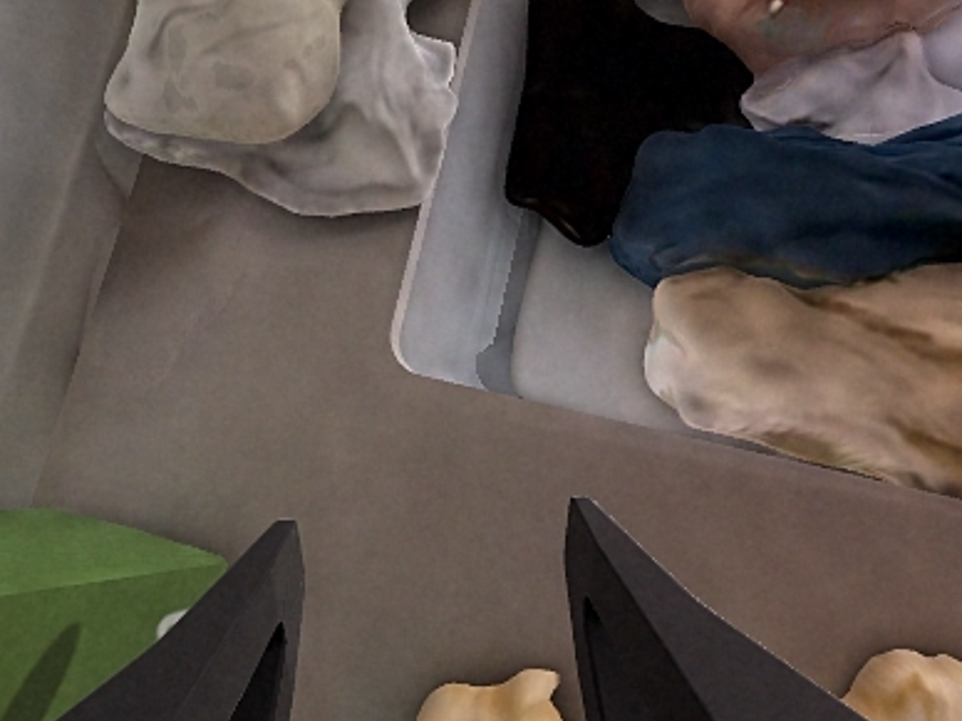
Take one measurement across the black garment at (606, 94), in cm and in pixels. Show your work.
Real size ~ 14.5 cm
Edge pixels: (508, 202), (670, 25)
Size in pixels = sqrt((670 - 508)**2 + (202 - 25)**2) = 240 px
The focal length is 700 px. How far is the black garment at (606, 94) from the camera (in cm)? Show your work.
Distance from the camera = focal length * real size / size in pixels = 700 * 14.5 / 240 = 42.3 cm
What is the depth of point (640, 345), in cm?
39.2
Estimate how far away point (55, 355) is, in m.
0.32
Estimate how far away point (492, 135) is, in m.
0.40
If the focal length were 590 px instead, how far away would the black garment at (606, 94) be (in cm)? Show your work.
Distance from the camera = focal length * real size / size in pixels = 590 * 14.5 / 240 = 35.6 cm
